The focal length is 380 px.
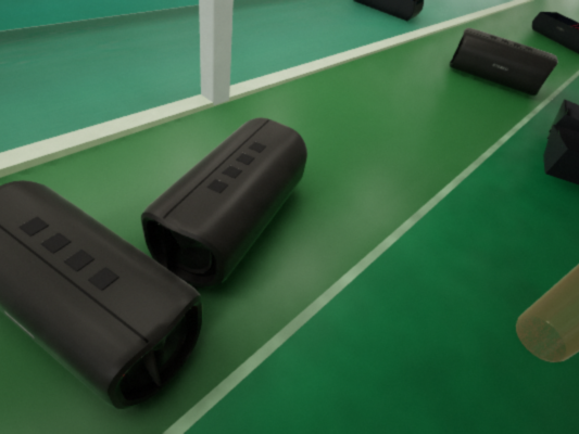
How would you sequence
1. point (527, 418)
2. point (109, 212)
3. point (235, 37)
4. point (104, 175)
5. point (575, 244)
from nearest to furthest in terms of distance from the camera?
point (527, 418), point (109, 212), point (104, 175), point (575, 244), point (235, 37)

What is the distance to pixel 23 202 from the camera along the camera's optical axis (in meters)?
0.363

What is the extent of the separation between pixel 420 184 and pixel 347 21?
29.77 inches

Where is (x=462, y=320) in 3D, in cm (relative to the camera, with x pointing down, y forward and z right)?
(12.5, 45.2, 20.8)

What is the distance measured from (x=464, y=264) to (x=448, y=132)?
358 millimetres

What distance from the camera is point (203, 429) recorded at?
1.095 feet

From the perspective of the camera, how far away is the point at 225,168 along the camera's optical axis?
1.445ft

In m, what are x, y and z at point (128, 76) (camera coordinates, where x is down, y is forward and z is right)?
(-0.269, 0.733, -0.307)

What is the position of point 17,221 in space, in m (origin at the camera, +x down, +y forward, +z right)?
(0.004, 0.346, -0.244)

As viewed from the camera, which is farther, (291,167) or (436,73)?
(436,73)

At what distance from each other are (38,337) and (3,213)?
0.405 ft

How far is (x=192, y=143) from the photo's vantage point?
61.8 centimetres

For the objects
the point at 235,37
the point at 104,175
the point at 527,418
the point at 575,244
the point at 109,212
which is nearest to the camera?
the point at 527,418

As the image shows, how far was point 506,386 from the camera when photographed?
0.401 m

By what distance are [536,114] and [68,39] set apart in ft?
3.471

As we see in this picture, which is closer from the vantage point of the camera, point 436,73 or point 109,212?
point 109,212

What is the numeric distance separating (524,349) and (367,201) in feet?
0.912

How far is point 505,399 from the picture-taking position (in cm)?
39.1

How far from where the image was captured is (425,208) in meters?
0.586

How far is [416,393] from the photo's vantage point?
1.255 feet

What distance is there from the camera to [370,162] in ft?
2.157

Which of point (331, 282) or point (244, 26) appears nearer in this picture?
point (331, 282)

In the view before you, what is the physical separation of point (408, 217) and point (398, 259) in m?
0.095
